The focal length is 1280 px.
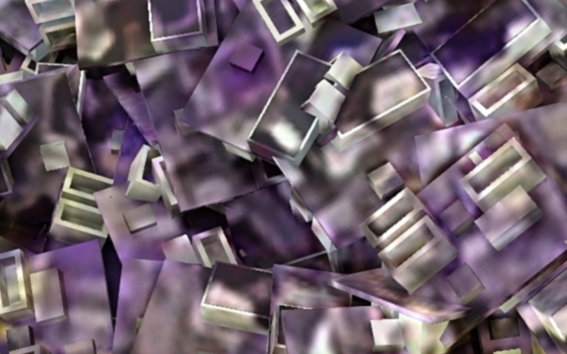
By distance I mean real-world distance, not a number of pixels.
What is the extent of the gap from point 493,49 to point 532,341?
0.051 metres

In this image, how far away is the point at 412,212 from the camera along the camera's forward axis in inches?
7.77

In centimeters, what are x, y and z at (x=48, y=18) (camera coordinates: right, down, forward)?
(-4.7, -3.1, 25.6)

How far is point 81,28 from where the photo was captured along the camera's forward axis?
9.37 inches

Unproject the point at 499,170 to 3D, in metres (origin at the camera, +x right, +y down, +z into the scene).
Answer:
(0.033, -0.001, 0.196)

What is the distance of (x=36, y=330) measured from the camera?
22.4 centimetres

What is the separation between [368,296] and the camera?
19.8 centimetres

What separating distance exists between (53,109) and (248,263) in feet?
0.148

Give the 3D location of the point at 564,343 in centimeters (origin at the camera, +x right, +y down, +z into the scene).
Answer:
(4.0, 2.4, 18.0)

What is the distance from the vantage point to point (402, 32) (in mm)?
223

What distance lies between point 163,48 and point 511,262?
0.256ft

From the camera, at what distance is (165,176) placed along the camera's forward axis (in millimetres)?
234

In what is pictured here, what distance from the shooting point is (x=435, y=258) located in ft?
0.639

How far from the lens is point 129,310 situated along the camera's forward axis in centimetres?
22.1

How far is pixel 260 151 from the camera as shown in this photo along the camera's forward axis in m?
0.216

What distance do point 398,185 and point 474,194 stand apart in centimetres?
2.1
